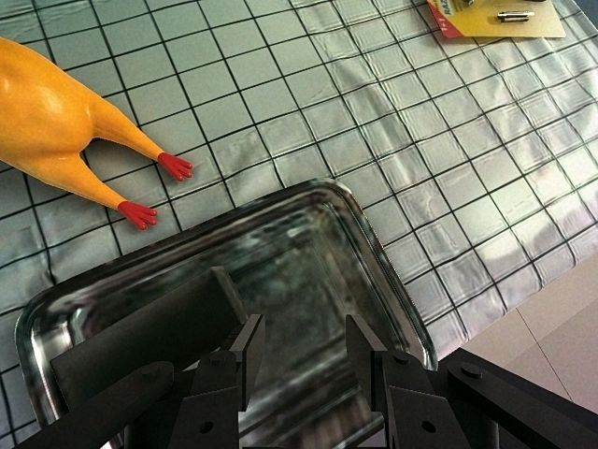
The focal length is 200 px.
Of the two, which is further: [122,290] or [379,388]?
[122,290]

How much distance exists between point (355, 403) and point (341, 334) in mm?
48

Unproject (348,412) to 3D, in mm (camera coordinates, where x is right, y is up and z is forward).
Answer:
(37, -140, 147)

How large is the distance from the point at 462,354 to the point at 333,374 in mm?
378

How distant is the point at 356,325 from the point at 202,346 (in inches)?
3.84

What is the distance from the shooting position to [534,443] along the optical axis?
4.3 cm

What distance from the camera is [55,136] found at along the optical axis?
13.5 centimetres

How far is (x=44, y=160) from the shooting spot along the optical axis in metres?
0.140

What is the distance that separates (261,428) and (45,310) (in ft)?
0.563

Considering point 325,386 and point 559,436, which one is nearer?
point 559,436

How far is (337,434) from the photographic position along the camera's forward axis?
13.8cm

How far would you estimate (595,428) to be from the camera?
214mm

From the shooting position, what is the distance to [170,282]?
0.520 ft

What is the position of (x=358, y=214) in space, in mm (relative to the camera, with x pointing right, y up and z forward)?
(49, 8, 163)

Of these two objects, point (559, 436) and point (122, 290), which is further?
point (122, 290)

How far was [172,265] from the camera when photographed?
0.525ft

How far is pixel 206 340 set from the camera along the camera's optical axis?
12.6 centimetres
